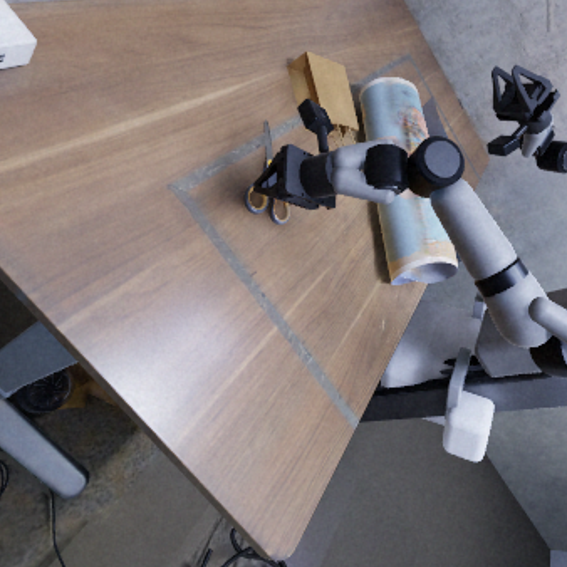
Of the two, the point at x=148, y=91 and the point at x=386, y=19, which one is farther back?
point at x=386, y=19

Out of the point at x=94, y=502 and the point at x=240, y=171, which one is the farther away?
point at x=94, y=502

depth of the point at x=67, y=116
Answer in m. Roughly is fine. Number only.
0.54

